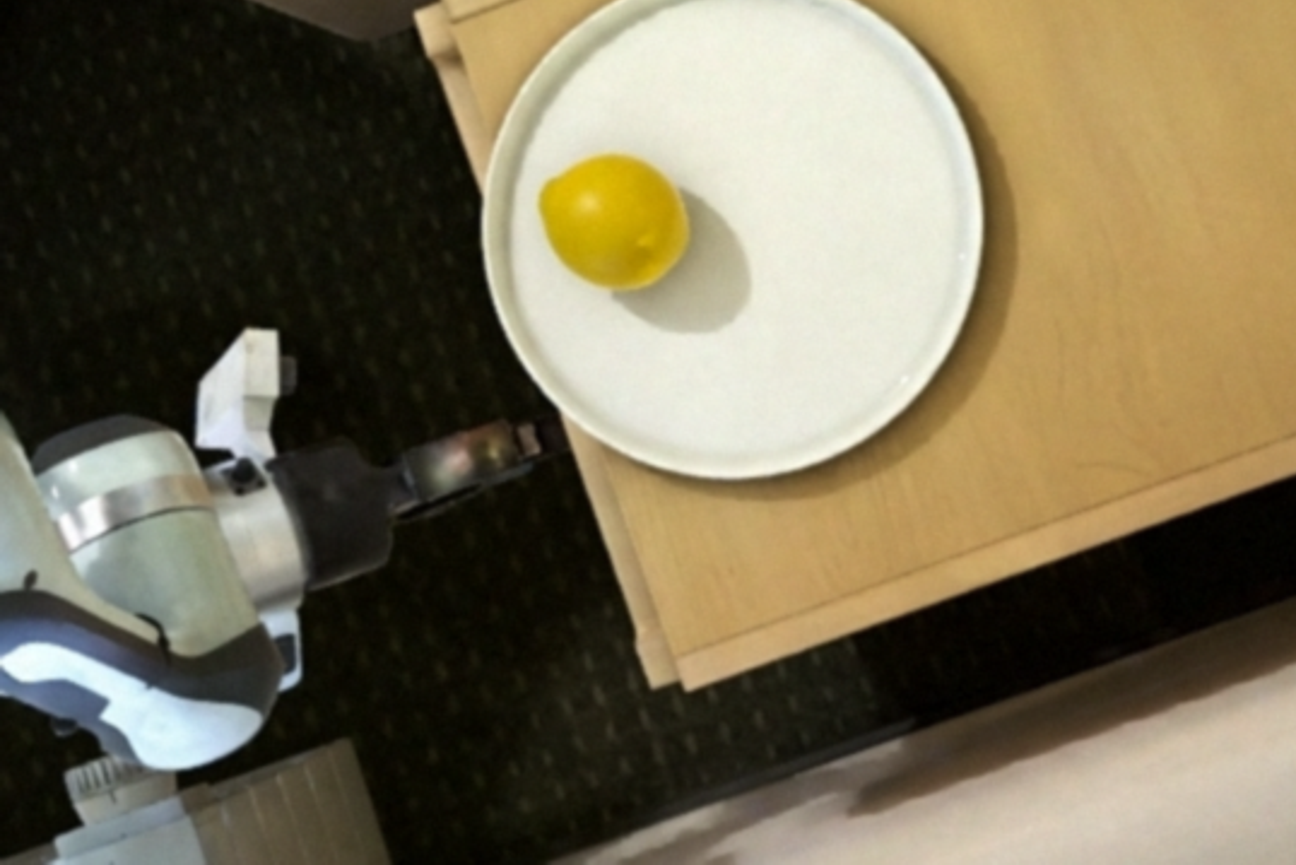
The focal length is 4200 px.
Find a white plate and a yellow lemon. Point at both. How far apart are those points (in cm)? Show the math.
White plate: pixel (779, 299), depth ≈ 220.5 cm
Yellow lemon: pixel (603, 232), depth ≈ 215.4 cm
Gap across the image ≈ 9.8 cm
Depth gap = 220.5 - 215.4 = 5.1 cm
Distance = √(gap across the image² + depth gap²) = √(9.8² + 5.1²) = 11.0 cm
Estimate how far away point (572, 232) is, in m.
2.16
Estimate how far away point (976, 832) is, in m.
1.99
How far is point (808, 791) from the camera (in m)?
2.62
